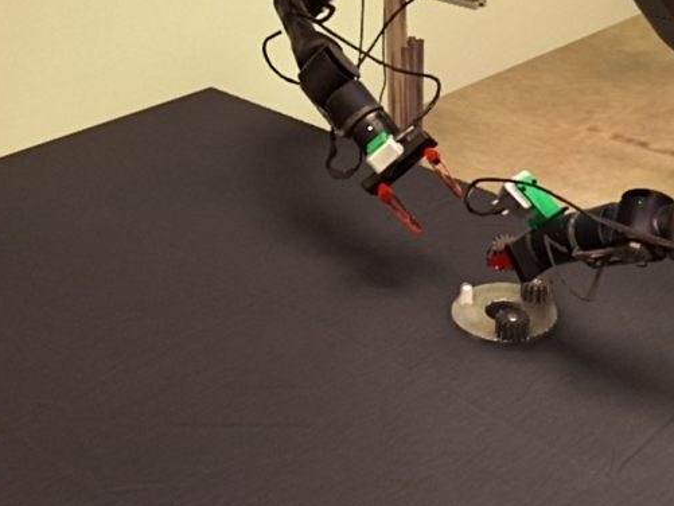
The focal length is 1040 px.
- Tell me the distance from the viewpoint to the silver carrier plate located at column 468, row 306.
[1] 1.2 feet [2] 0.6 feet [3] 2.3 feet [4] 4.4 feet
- [4] 4.4 feet
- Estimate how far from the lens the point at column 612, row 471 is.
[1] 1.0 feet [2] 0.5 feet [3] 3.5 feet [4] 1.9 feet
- [3] 3.5 feet
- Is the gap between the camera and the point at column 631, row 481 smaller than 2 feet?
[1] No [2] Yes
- [1] No
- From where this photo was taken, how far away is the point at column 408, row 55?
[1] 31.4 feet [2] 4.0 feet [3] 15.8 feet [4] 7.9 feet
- [4] 7.9 feet
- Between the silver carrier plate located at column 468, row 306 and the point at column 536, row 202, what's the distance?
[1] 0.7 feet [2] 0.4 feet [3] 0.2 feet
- [1] 0.7 feet
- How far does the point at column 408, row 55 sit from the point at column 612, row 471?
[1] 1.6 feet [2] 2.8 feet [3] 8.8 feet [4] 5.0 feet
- [4] 5.0 feet
